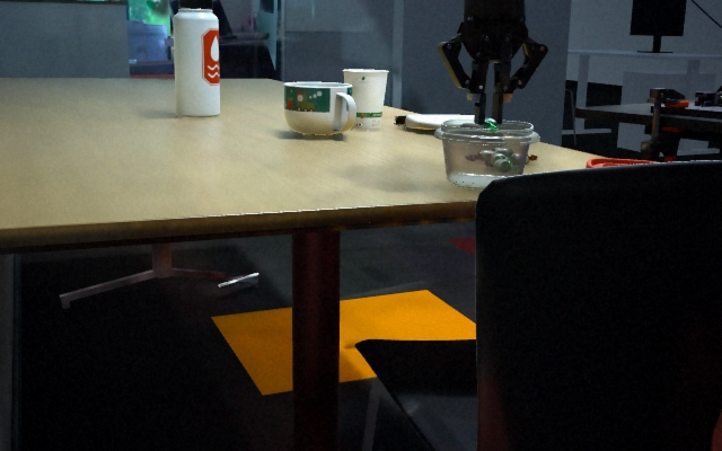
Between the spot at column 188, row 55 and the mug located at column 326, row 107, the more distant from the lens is the spot at column 188, row 55.
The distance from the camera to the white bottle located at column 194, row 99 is 165.3 centimetres.
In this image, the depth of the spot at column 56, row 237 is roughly 76.0 centimetres.
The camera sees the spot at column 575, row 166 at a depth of 118.2 centimetres.
